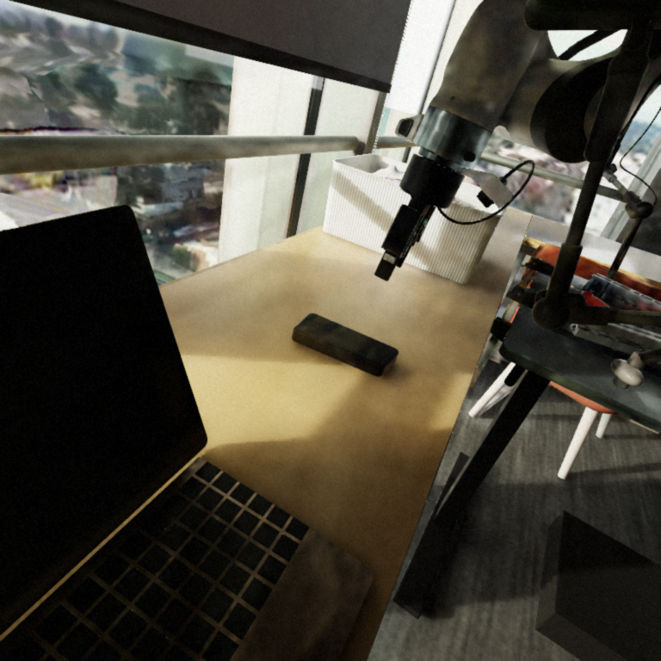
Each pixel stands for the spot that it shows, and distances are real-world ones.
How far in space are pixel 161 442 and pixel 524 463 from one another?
1.574 m

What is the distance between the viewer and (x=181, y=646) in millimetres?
247

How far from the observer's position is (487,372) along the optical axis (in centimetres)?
208.1

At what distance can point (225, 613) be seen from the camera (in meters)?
0.266

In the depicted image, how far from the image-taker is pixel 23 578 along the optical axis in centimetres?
25.2

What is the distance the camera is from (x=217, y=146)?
2.269 feet

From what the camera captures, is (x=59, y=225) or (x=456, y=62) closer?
(x=59, y=225)

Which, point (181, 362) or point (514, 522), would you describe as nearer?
point (181, 362)

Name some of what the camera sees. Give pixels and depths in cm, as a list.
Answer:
- black rectangular block (312, 334): 55.8 cm

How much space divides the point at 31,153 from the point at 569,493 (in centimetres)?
176.7

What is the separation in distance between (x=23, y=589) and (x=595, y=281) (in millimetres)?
1094

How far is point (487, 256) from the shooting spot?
1.123 meters

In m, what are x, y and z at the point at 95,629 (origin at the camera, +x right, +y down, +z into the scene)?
(-0.139, 0.177, 0.245)

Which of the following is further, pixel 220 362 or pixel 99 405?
pixel 220 362

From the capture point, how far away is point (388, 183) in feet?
2.855

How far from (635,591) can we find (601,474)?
61.5 cm

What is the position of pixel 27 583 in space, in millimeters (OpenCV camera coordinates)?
(-186, 155, 254)

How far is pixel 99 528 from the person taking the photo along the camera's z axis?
11.58 inches
